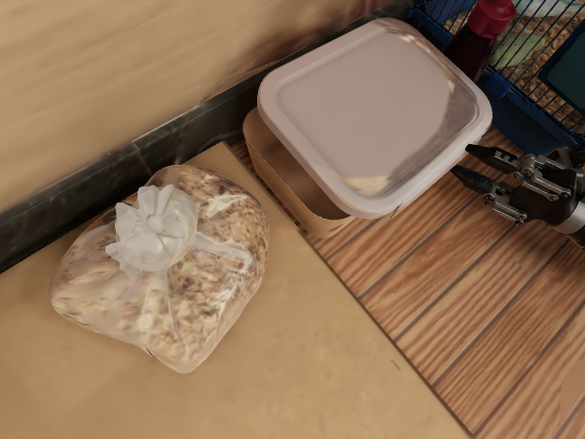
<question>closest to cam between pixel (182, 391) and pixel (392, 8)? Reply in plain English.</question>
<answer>Of pixel (182, 391) and pixel (392, 8), the shallower in depth is pixel (182, 391).</answer>
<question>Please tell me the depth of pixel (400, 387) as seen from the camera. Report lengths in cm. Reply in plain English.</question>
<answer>The camera sees pixel (400, 387) at a depth of 44.4 centimeters.</answer>
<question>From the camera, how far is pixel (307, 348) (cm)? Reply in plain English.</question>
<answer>The depth of pixel (307, 348) is 45.3 centimeters.</answer>
